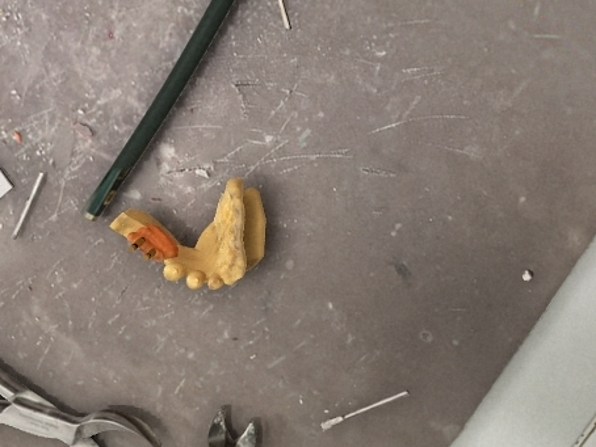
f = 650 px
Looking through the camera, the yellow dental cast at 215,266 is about 24.9 centimetres away.
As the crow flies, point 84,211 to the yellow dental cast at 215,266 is 6.0 centimetres.
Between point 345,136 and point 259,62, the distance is 4.2 centimetres.
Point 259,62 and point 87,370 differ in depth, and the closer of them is point 259,62.
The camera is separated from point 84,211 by 26.5 centimetres.
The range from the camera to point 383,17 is 22.7 centimetres.
